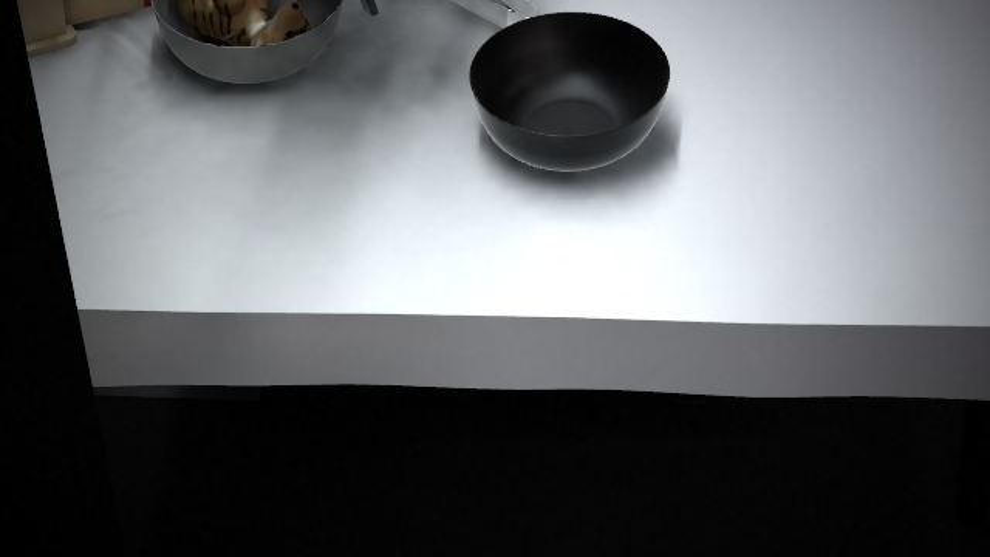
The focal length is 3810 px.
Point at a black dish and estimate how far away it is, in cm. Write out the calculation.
Pixel: (568, 62)
Edge pixels: (472, 92), (666, 92)
Apparent size = 666 - 472 = 194 px
Physical size ≈ 16.5 cm
Distance from the camera = focal length × physical size / apparent size = 3810 × 16.5 / 194 = 324.0 cm
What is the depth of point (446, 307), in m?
3.098
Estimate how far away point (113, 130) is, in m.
3.280
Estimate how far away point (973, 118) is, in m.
3.264
